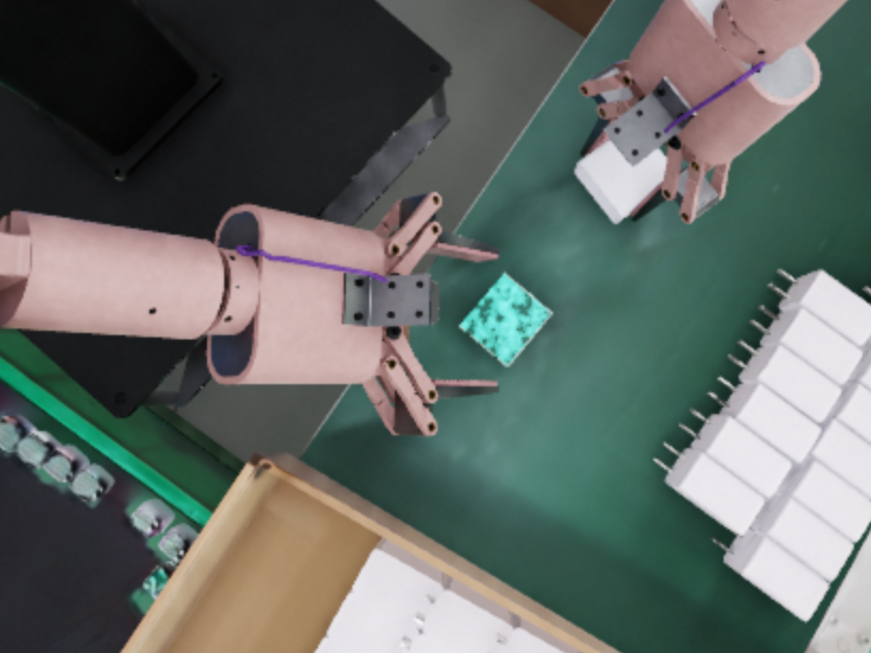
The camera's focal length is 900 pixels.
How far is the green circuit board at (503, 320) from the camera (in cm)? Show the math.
Actual size ≈ 4.8 cm
Opposite edges: (482, 347), (528, 292)
Size in the image = √((528 − 482)² + (347 − 292)²) = 72 px
Depth = focal length × actual size ÷ size in the image = 900 × 4.8 ÷ 72 = 60.0 cm
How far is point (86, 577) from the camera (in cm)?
118.7
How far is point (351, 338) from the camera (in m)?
0.475
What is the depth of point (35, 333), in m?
1.021
